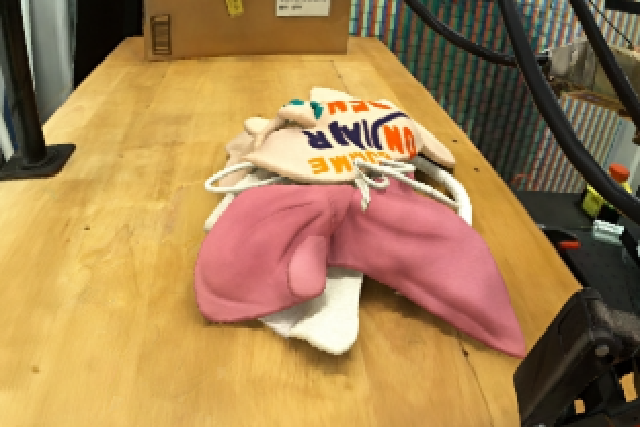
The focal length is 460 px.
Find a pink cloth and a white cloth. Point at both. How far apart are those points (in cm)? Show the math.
Pink cloth: pixel (280, 228), depth ≈ 31.2 cm
White cloth: pixel (327, 333), depth ≈ 28.6 cm
Offset across the image ≈ 7.3 cm
Depth offset = 31.2 - 28.6 = 2.6 cm
Straight-line distance = √(offset across the image² + depth offset²) = √(7.3² + 2.6²) = 7.7 cm
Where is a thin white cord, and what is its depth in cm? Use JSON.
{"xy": [398, 167], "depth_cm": 36.8}
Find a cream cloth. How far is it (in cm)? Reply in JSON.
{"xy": [312, 126], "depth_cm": 41.5}
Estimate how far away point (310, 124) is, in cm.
41.2
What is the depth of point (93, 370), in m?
0.271
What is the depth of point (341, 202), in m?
0.328
